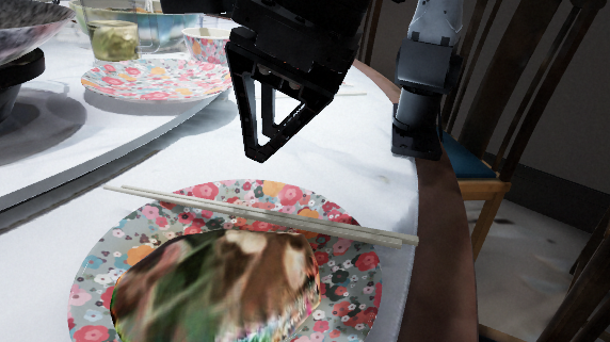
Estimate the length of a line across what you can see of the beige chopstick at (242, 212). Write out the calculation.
Actual size ≈ 26.6 cm
Edge pixels: (104, 185), (401, 244)
Size in the image = sqrt((401 - 104)^2 + (244 - 185)^2) = 303 px
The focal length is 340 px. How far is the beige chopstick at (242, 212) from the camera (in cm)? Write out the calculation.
Depth = focal length * actual size / size in the image = 340 * 26.6 / 303 = 29.8 cm
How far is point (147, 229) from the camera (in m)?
0.28
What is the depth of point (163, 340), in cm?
20.2
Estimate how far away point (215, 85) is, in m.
0.54
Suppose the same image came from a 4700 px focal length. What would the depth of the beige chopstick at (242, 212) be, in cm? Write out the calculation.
Depth = focal length * actual size / size in the image = 4700 * 26.6 / 303 = 412.6 cm
